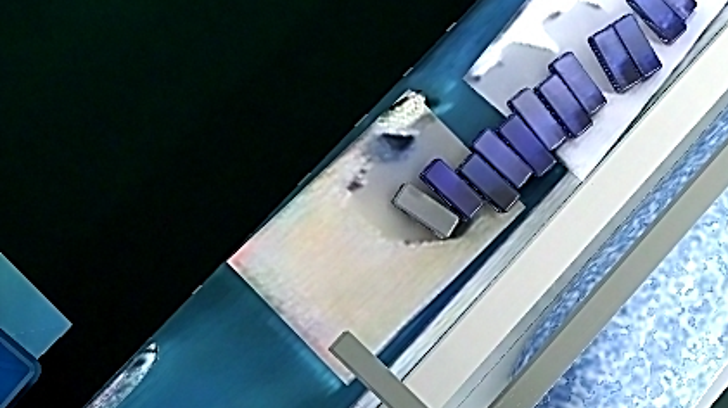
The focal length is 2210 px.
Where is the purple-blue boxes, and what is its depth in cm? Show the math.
Location: (445, 182)
Opposite edges: (427, 165), (475, 213)
Span in pixels = sqrt((475 - 427)**2 + (213 - 165)**2) = 68 px
True span ~ 14.4 cm
Distance = focal length * true span / span in pixels = 2210 * 14.4 / 68 = 468.0 cm
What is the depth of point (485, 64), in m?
4.769
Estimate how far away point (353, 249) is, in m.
4.641
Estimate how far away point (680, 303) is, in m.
4.177
